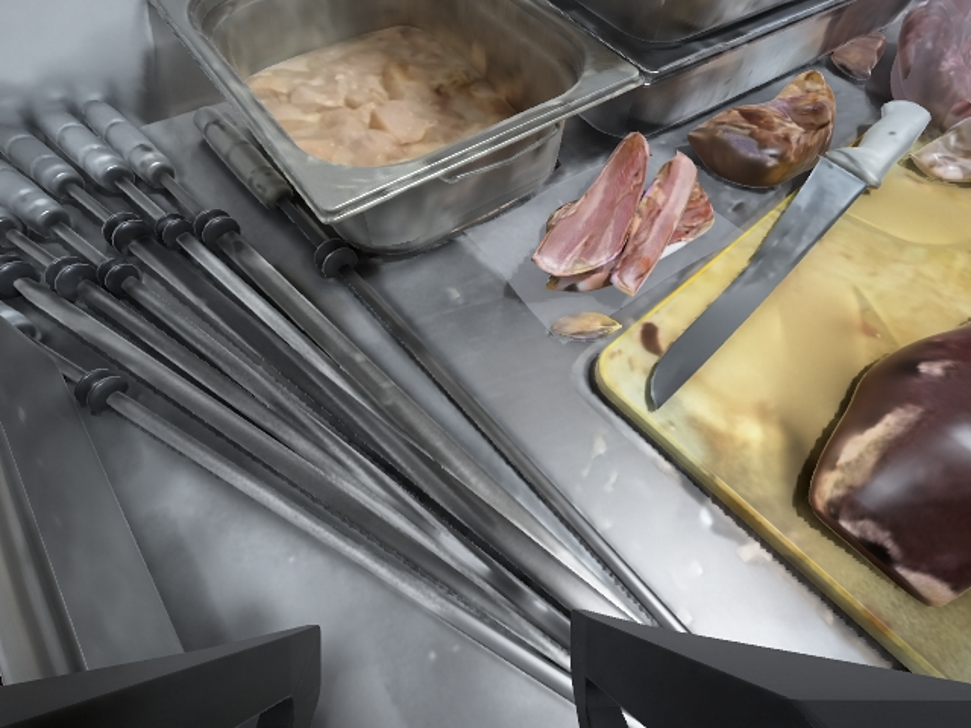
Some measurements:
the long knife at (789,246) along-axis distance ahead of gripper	283 mm
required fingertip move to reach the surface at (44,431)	Left 211 mm / up 26 mm / forward 147 mm
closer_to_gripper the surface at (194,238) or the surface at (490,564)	The surface at (490,564)
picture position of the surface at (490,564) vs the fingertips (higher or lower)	Higher
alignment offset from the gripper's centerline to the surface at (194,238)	Left 218 mm / up 157 mm
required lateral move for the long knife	Right
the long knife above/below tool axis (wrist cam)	Up 150 mm
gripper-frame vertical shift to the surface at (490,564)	Down 50 mm
